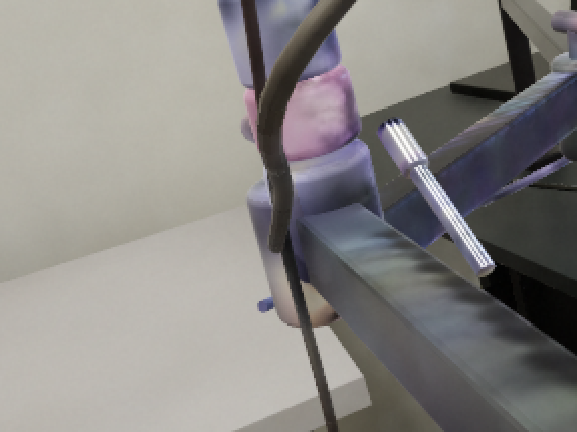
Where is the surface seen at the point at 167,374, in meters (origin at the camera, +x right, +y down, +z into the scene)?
(-0.133, 0.177, 1.092)

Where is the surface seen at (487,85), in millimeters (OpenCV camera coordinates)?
(307, -202, 1475)

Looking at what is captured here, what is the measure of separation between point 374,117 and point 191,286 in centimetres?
43.7

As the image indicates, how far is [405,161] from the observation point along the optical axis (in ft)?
0.95

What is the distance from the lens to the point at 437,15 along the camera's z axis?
63.82 inches

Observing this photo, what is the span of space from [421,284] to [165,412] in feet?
2.70

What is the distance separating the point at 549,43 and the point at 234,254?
78.0 cm

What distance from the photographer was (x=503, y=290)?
4.913 ft

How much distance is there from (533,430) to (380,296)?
7.2cm

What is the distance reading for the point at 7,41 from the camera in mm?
1494

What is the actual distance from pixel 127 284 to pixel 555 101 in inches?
40.83

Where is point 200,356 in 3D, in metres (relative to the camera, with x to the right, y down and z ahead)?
(-0.099, 0.160, 1.113)

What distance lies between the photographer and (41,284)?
4.995ft

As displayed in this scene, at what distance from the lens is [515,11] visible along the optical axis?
35.68 inches

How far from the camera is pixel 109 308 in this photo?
1341 millimetres

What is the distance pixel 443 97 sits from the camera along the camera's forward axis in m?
1.57

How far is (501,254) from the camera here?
0.91 m
